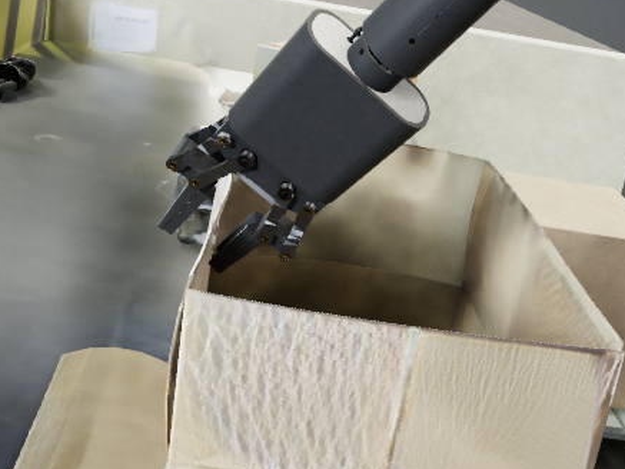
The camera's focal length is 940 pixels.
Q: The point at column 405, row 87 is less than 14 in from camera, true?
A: No.
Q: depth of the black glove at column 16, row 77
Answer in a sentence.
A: The black glove at column 16, row 77 has a depth from the camera of 89.0 in.
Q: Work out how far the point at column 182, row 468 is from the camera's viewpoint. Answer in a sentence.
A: The distance between the lens and the point at column 182, row 468 is 23.9 in.
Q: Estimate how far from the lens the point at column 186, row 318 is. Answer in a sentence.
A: The point at column 186, row 318 sits 22.4 in from the camera.
